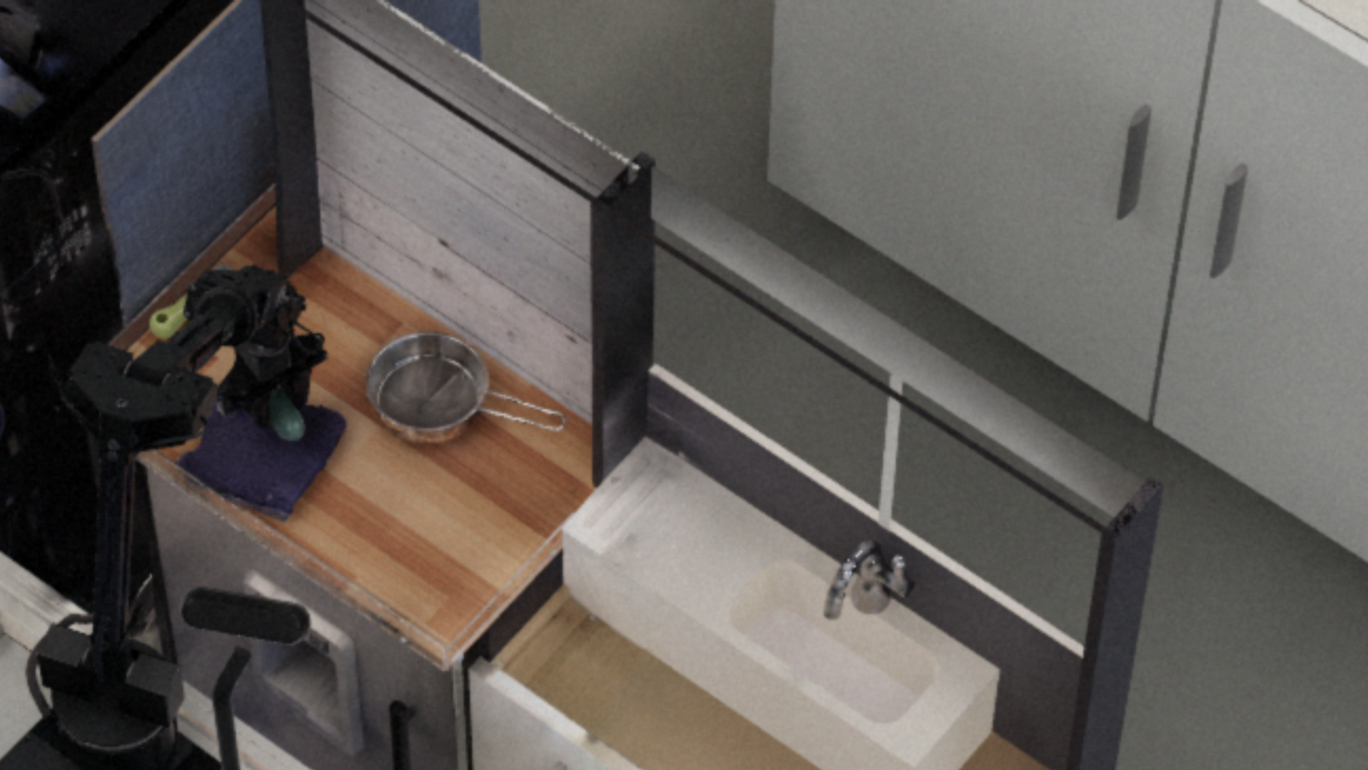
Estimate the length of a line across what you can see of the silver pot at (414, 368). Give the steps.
Physical size ≈ 7.7 cm
Edge pixels: (459, 337), (469, 427)
Size in pixels = √((469 - 459)² + (427 - 337)²) = 91 px
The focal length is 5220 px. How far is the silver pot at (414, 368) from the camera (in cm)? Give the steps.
Depth = focal length × physical size / size in pixels = 5220 × 7.7 / 91 = 441.7 cm
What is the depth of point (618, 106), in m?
5.04
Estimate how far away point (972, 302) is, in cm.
483.3
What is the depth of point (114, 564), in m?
3.89
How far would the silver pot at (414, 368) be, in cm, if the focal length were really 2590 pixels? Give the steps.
Depth = focal length × physical size / size in pixels = 2590 × 7.7 / 91 = 219.2 cm
